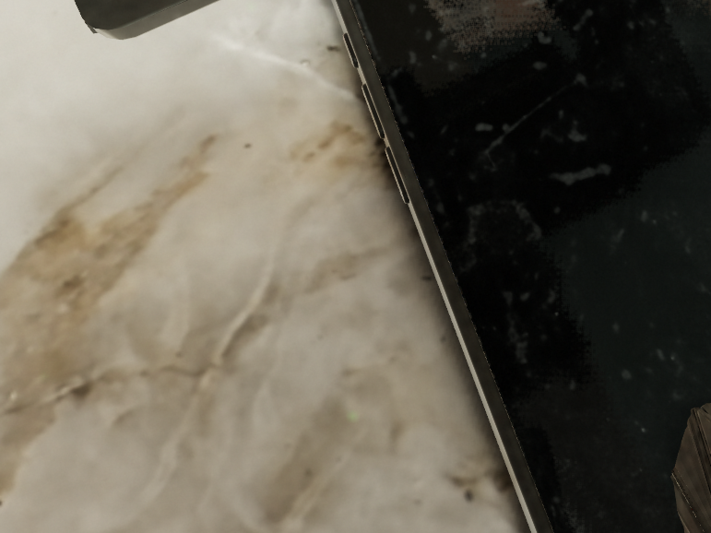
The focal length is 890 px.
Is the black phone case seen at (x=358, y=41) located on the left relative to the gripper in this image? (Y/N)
N

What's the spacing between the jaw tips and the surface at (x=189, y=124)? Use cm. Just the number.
9.7

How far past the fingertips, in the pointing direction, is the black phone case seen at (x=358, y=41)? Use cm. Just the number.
9.7

